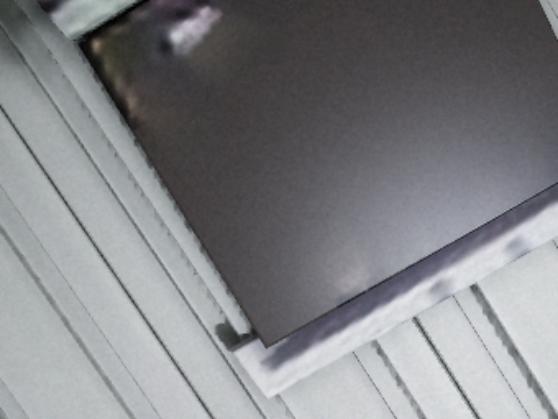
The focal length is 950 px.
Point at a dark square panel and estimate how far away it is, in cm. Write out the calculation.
Location: (376, 112)
Edges: (179, 208), (541, 5)
Apparent size = sqrt((541 - 179)^2 + (208 - 5)^2) = 415 px
Actual size: about 15.3 cm
Depth = focal length * actual size / apparent size = 950 * 15.3 / 415 = 35.0 cm
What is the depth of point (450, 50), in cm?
35.2
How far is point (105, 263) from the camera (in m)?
0.38
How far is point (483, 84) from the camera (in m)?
0.35
